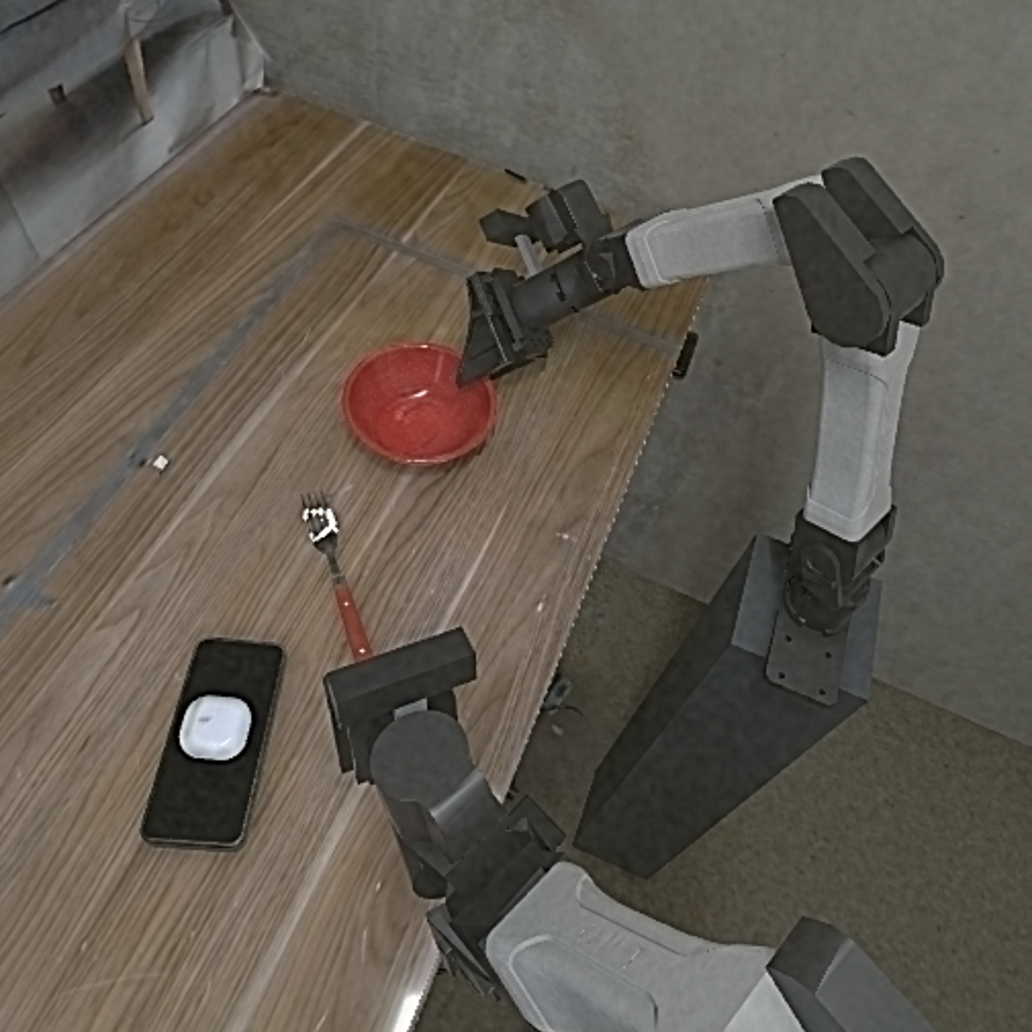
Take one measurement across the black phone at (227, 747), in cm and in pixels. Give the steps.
Physical span ~ 8.2 cm
Opposite edges: (167, 734), (265, 756)
Span in the image = sqrt((265 - 167)**2 + (756 - 734)**2) = 100 px
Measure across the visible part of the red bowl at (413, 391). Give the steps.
Physical span ~ 16.2 cm
Opposite edges: (353, 369), (486, 436)
Span in the image = sqrt((486 - 353)**2 + (436 - 369)**2) = 149 px
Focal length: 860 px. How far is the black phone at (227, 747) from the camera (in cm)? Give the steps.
Distance from the camera = focal length * physical span / span in the image = 860 * 8.2 / 100 = 70.5 cm
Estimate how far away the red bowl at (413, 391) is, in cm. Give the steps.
Distance from the camera = focal length * physical span / span in the image = 860 * 16.2 / 149 = 93.5 cm
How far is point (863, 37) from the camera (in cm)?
96.6
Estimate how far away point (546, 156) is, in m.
1.23
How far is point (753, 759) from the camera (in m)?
1.01
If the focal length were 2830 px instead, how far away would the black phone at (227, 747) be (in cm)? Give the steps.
Distance from the camera = focal length * physical span / span in the image = 2830 * 8.2 / 100 = 232.1 cm
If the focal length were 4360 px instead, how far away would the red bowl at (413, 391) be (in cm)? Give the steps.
Distance from the camera = focal length * physical span / span in the image = 4360 * 16.2 / 149 = 474.0 cm
